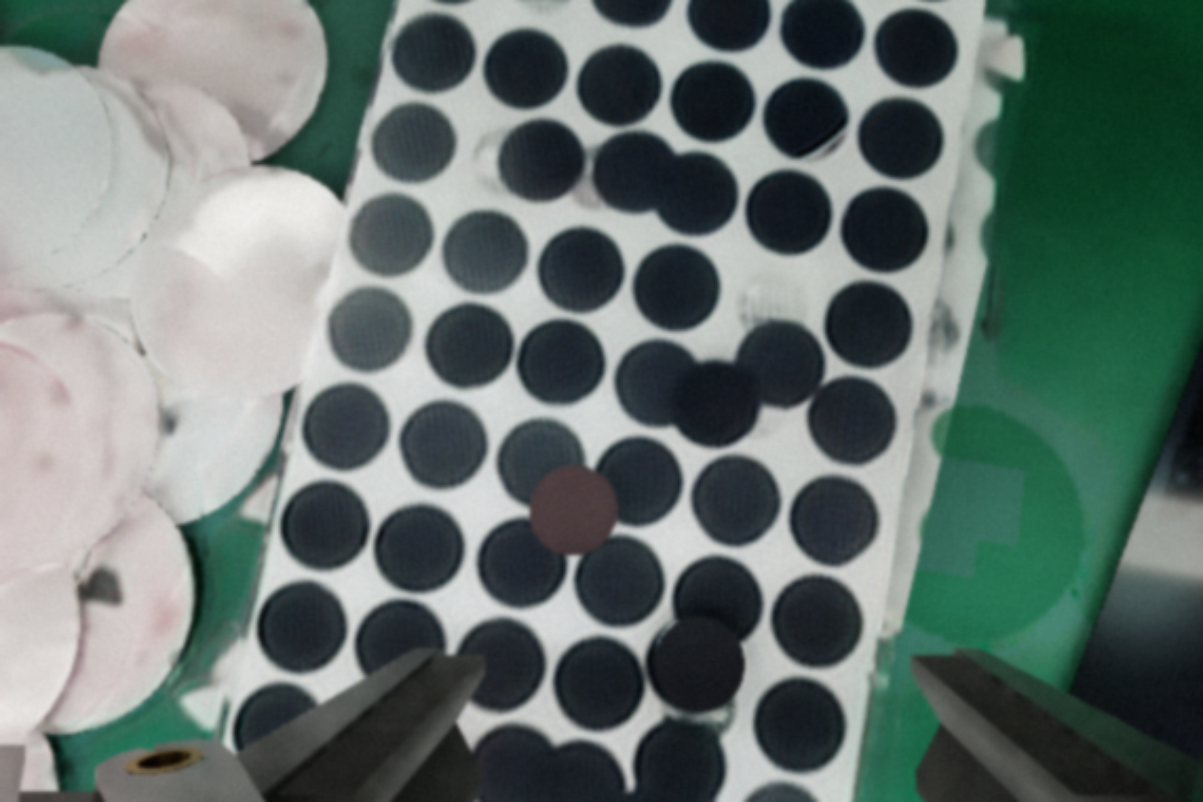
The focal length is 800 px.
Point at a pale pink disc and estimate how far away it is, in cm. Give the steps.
Position in the image: (205, 321)
Opposite edges: (200, 394), (259, 164)
Apparent size = √((259 − 200)² + (394 − 164)²) = 237 px
True size ≈ 5.0 cm
Depth = focal length × true size ÷ apparent size = 800 × 5.0 ÷ 237 = 16.9 cm
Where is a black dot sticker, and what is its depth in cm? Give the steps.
Position in the image: (716, 659)
Opposite edges: (699, 616), (699, 713)
Apparent size = 713 − 616 = 97 px
True size ≈ 1.8 cm
Depth = focal length × true size ÷ apparent size = 800 × 1.8 ÷ 97 = 14.8 cm
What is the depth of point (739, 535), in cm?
15.8
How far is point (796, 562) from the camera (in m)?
0.158
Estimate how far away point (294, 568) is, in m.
0.158
